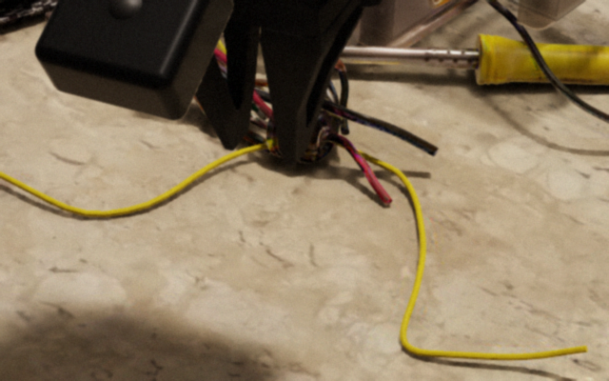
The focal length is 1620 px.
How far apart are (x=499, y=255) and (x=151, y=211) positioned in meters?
0.148

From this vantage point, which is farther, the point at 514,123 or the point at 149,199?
the point at 514,123

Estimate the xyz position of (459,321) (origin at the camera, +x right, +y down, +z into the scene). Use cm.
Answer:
(6.1, 5.2, 63.9)

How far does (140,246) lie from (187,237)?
0.020 metres

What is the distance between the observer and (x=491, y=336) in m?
0.632

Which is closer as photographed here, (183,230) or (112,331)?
(112,331)

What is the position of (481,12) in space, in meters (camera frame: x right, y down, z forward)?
(0.089, -0.090, 0.818)

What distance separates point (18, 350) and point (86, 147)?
0.131 metres

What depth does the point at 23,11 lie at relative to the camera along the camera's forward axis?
796mm

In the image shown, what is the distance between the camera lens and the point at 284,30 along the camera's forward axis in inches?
19.62

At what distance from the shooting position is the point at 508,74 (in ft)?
2.479

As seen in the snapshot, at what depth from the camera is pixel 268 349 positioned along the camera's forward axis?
0.625 meters

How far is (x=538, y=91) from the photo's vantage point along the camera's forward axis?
30.07 inches

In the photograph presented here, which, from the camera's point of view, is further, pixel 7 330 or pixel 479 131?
pixel 479 131

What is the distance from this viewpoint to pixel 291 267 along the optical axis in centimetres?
66.2

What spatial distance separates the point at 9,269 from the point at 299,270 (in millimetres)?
118

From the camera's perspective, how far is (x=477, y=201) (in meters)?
0.698
